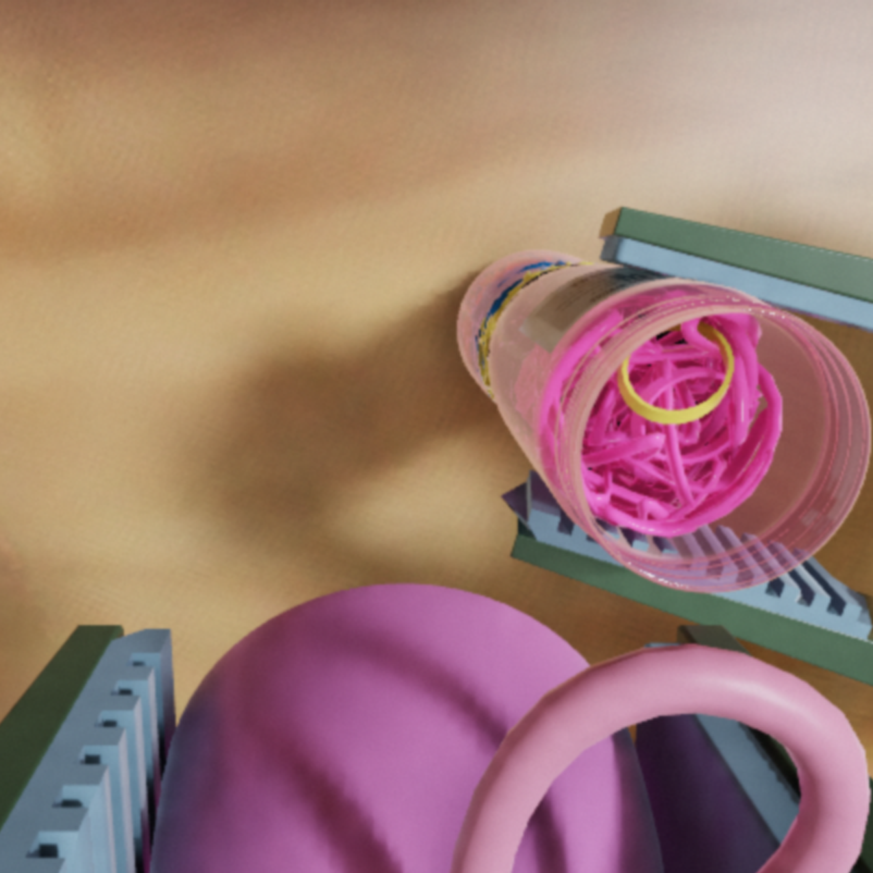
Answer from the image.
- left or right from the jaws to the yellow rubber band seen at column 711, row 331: Right
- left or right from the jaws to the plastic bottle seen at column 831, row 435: Right
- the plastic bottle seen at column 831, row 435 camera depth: 11.1 cm
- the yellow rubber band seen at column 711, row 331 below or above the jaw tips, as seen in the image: Above
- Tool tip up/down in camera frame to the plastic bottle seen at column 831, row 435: Up
